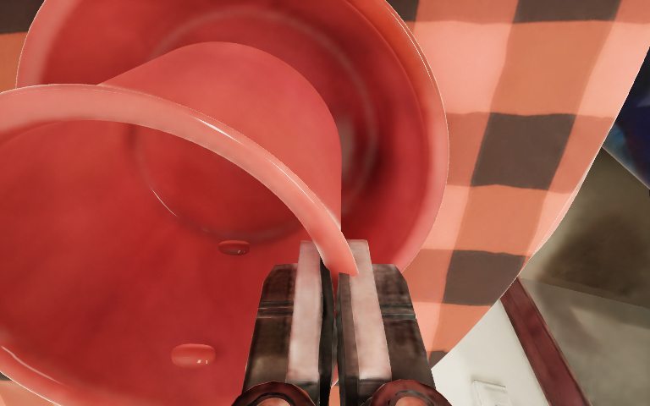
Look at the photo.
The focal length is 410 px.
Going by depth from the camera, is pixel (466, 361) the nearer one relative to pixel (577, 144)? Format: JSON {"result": false}
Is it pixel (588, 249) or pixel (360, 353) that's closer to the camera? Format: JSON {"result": "pixel (360, 353)"}
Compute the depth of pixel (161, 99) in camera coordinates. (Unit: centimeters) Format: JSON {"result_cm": 6.1}
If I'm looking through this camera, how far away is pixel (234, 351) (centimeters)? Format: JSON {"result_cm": 12.0}
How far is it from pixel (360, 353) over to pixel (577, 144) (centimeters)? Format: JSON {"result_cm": 18.9}
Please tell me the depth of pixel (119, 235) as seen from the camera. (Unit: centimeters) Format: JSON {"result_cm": 13.7}
